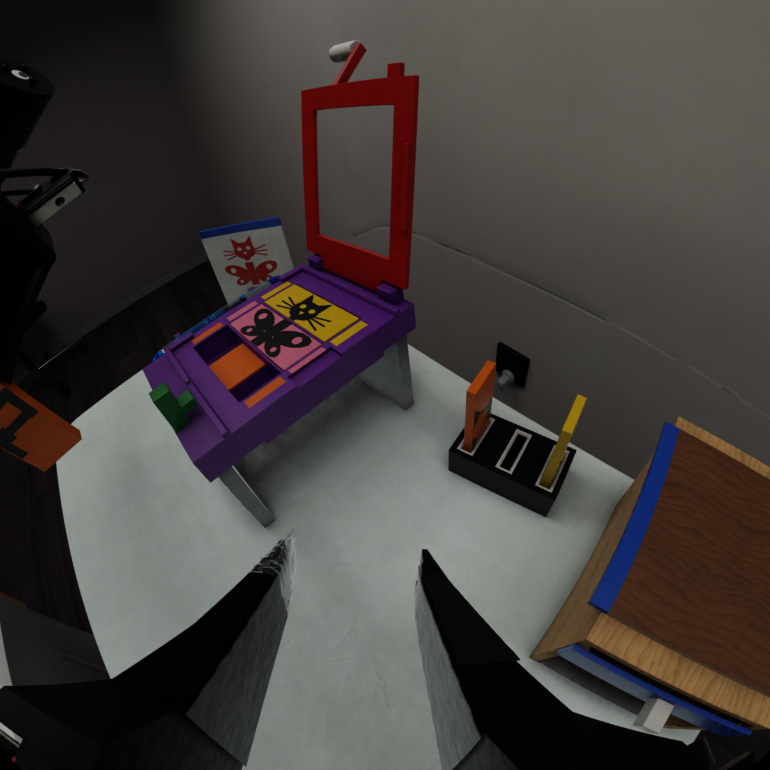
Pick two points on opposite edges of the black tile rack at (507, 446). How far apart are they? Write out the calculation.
Physical span ≈ 5.8 cm
Opposite edges: (494, 492), (523, 427)
Span in the image = √((523 - 494)² + (492 - 427)²) = 71 px
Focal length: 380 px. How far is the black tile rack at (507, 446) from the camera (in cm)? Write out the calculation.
Depth = focal length × physical span / span in the image = 380 × 5.8 / 71 = 31.0 cm
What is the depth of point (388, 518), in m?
0.296
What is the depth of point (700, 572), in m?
0.120
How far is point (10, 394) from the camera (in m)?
0.112
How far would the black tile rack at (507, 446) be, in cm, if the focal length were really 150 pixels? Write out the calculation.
Depth = focal length × physical span / span in the image = 150 × 5.8 / 71 = 12.3 cm
